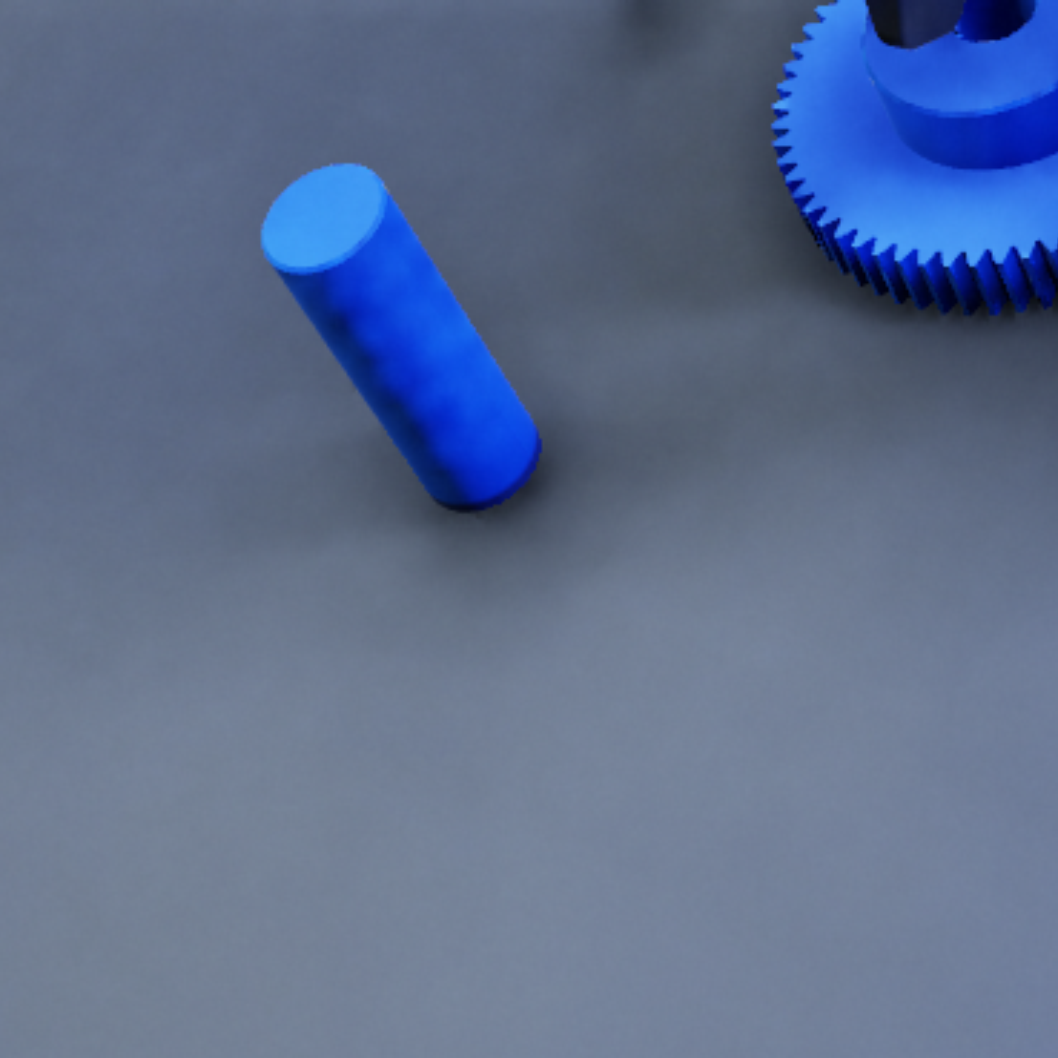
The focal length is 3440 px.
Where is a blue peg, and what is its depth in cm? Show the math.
Location: (336, 273)
Edge pixels: (348, 375), (458, 302)
Size in pixels = √((458 - 348)² + (375 - 302)²) = 132 px
Real size ≈ 1.6 cm
Depth = focal length · real size / size in pixels = 3440 · 1.6 / 132 = 41.7 cm
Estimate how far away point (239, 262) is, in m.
0.48
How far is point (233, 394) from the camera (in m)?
0.47
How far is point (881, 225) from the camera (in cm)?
42.0
